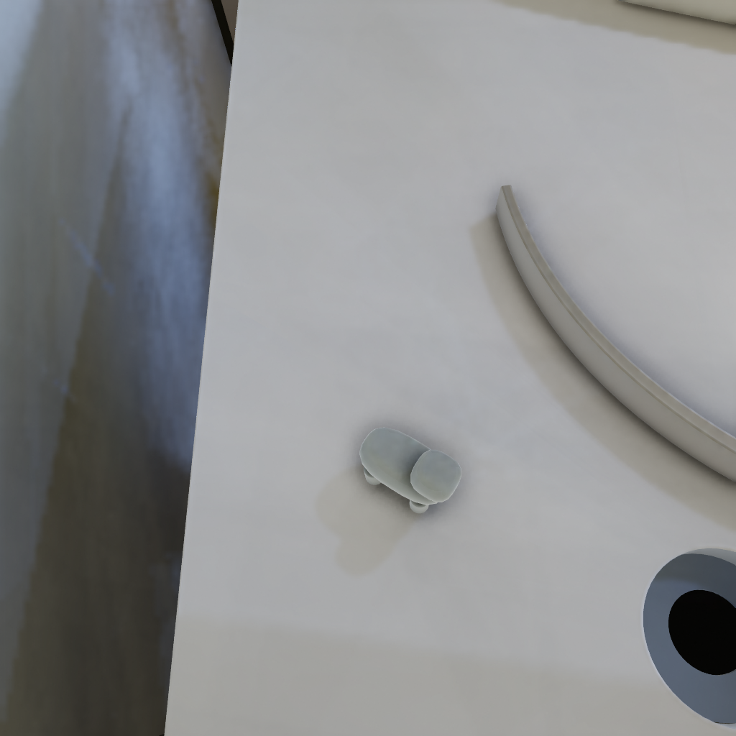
> What's the distance to point (678, 328) from the camera position?
About 29 centimetres
> How do point (24, 254) and point (656, 388) compare, which is closer to the camera?
Point (656, 388)
> please estimate depth for the grey curved strip near (620, 375)
About 26 centimetres
